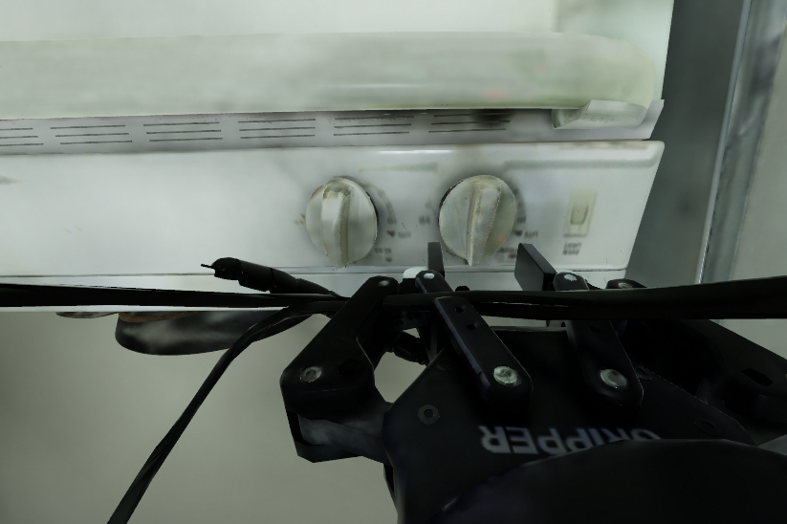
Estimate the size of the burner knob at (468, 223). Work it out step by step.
Real span ≈ 5.5 cm
Edges: (446, 246), (507, 185)
Span in pixels = √((507 − 446)² + (246 − 185)²) = 86 px
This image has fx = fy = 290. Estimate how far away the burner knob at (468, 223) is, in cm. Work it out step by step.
Distance from the camera = focal length × real span ÷ span in pixels = 290 × 5.5 ÷ 86 = 18.5 cm
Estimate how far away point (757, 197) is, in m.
0.164
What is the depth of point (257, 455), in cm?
120.1
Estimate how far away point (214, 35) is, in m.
0.132
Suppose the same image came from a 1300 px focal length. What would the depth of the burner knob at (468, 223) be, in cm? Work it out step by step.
Distance from the camera = focal length × real span ÷ span in pixels = 1300 × 5.5 ÷ 86 = 83.1 cm
